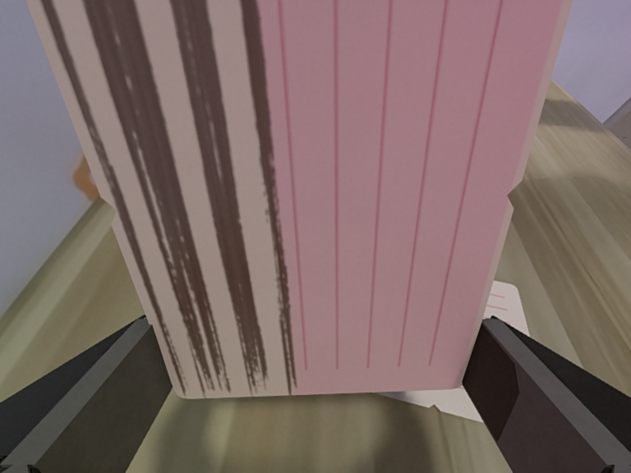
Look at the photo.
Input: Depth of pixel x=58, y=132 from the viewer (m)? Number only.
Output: 0.184
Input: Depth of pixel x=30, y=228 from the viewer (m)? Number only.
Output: 0.178
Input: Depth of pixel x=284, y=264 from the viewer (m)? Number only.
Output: 0.067
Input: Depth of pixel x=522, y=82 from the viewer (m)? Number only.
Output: 0.051
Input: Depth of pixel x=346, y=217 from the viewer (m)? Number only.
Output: 0.062
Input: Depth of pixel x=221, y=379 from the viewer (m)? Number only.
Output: 0.083
